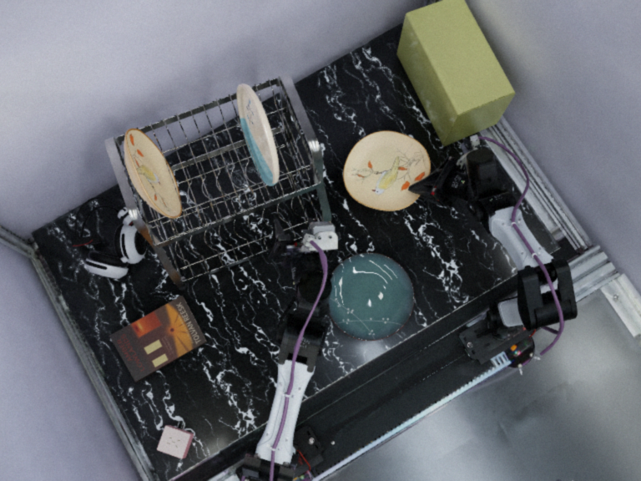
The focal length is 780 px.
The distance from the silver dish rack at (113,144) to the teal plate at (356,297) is 69cm.
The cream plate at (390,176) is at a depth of 186cm.
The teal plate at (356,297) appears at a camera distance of 190cm.
